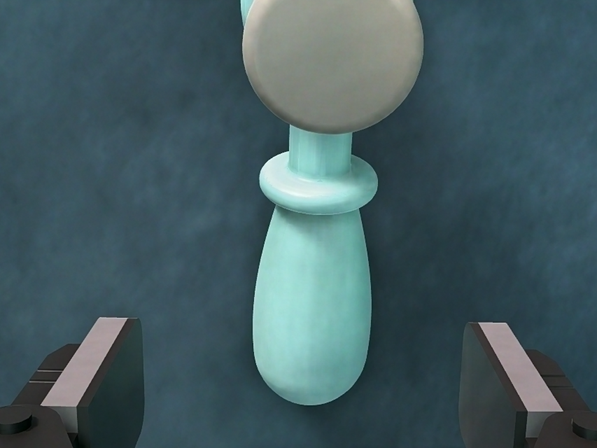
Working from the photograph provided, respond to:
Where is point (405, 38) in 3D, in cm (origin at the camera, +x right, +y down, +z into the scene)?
(2.0, -3.4, 15.6)

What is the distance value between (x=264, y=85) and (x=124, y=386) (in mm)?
60

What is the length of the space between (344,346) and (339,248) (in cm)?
2.7

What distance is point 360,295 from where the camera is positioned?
21.6cm

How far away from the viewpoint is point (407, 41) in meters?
0.156

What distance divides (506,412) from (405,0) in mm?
75

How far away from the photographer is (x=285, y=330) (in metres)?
0.215

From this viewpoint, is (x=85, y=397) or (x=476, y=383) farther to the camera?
(x=476, y=383)

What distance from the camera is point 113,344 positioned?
0.139 metres

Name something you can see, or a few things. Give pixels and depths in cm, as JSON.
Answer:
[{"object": "teal toy hammer", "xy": [323, 50], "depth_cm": 15.7}]

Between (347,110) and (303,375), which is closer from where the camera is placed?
(347,110)

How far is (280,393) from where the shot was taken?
22.8 cm

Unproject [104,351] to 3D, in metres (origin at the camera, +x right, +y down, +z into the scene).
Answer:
(-0.031, 0.020, 0.137)

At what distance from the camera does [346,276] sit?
0.210 meters

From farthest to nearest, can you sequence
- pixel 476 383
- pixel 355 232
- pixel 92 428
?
pixel 355 232 → pixel 476 383 → pixel 92 428

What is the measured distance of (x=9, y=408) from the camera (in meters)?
0.112

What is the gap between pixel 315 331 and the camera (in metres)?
0.213

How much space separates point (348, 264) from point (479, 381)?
72mm
